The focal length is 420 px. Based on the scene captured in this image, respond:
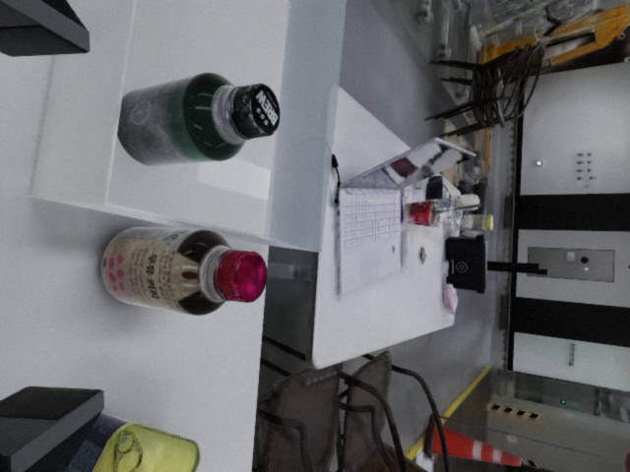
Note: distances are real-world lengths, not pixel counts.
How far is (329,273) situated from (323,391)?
0.720 metres

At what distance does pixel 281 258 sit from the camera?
6.173 feet

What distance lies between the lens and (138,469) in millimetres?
321

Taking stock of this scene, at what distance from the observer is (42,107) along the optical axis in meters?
0.298

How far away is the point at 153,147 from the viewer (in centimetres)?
32.3

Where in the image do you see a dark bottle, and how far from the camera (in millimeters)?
(173, 125), 300 millimeters

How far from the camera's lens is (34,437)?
0.350ft

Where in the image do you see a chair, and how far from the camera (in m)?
(309, 399), 1.362 m

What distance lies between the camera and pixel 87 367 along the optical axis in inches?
13.05

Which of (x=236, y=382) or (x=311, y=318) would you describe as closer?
(x=236, y=382)

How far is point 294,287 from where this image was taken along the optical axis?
198.3cm

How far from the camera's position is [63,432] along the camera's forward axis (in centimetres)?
11.6

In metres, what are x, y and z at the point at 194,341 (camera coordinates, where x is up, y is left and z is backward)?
(-0.108, 0.123, -0.427)

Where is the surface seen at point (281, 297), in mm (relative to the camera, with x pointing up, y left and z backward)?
(-278, 154, -1891)

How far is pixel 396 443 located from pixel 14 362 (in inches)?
55.24

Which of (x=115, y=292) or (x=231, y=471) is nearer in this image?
(x=115, y=292)

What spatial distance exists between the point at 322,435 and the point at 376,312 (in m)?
0.607

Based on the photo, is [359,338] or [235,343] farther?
[359,338]

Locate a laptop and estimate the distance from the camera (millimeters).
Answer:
(378,195), 1056 millimeters

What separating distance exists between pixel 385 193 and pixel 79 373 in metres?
0.879
